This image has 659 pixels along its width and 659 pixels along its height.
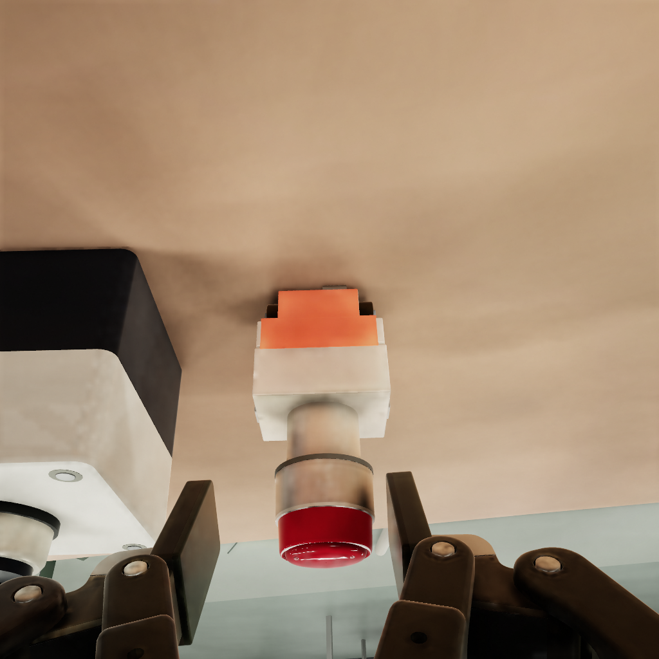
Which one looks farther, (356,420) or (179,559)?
(356,420)

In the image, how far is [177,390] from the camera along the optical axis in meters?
0.215

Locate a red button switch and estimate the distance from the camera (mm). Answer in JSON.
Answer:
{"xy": [319, 379], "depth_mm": 168}

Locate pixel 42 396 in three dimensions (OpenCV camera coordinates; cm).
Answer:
(-6.8, 1.6, 14.1)

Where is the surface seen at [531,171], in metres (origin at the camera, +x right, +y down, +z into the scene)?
(0.051, -0.040, 0.153)

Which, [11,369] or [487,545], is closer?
[487,545]

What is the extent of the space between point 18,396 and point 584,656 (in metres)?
0.133

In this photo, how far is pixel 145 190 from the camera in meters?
0.154

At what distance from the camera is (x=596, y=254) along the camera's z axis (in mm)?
179

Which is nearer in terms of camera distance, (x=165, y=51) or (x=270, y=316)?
(x=165, y=51)

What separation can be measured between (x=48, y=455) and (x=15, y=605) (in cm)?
3.4

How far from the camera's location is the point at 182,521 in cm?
13.7

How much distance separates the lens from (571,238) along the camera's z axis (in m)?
0.173

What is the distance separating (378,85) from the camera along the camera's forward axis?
0.132 m

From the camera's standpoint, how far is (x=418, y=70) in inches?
5.09

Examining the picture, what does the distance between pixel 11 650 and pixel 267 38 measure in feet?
0.400

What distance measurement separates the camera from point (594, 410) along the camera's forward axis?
0.855 feet

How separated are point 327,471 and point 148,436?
58mm
